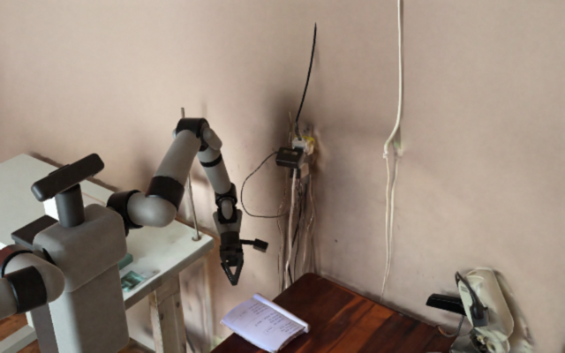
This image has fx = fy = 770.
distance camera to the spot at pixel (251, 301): 2.2 meters
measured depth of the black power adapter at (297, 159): 2.1 meters
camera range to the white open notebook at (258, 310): 2.2 meters
